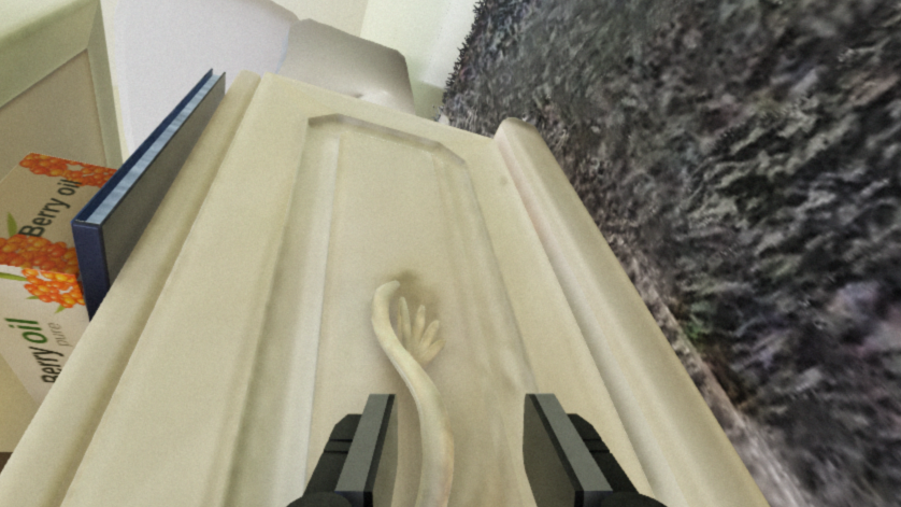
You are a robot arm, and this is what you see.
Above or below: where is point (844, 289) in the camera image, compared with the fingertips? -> Above.
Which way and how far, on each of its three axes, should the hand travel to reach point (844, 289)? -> Right: 17.2 centimeters / up: 1.8 centimeters / forward: 8.0 centimeters.
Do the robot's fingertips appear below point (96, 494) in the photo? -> No.
